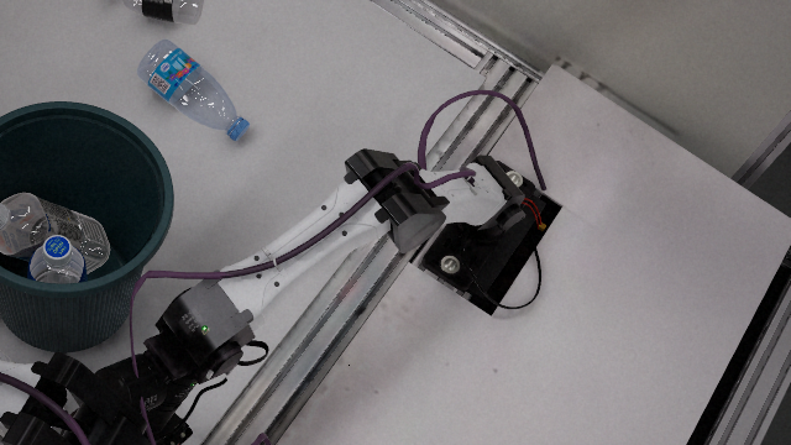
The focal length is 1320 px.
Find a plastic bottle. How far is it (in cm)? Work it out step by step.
Pixel: (179, 76)
Edges: (147, 52), (235, 126)
Span in the image = sqrt((235 - 147)^2 + (126 - 52)^2) = 115 px
Actual span ≈ 14.9 cm
Distance from the camera = focal length * actual span / span in the image = 1320 * 14.9 / 115 = 171.0 cm
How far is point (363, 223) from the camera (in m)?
1.34
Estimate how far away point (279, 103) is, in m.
1.81
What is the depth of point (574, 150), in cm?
187.1
